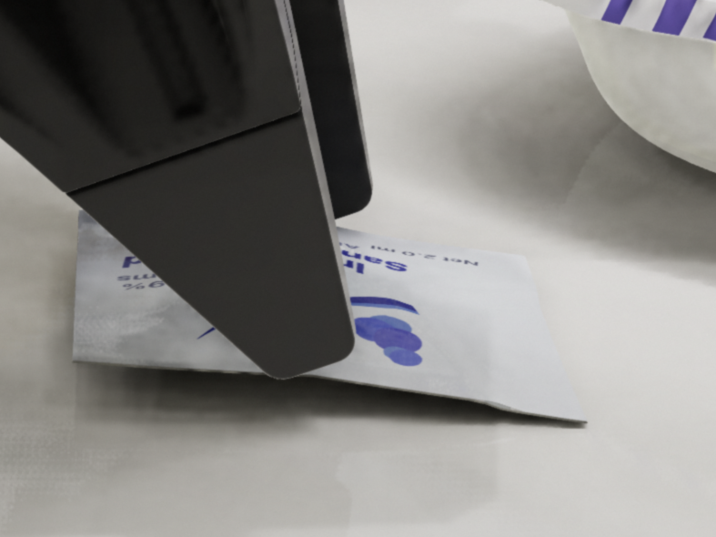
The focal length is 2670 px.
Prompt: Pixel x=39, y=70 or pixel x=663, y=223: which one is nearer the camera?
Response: pixel x=39, y=70

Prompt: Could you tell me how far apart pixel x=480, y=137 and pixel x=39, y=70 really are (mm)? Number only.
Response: 151

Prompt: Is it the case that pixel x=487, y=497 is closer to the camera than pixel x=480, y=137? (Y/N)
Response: Y

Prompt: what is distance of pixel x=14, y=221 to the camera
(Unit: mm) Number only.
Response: 386

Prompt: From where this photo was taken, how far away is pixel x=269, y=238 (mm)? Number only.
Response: 304

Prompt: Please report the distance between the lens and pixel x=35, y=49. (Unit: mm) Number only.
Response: 288

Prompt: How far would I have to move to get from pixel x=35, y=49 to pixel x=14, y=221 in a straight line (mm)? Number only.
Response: 100

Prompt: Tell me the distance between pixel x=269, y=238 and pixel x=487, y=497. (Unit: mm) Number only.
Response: 38

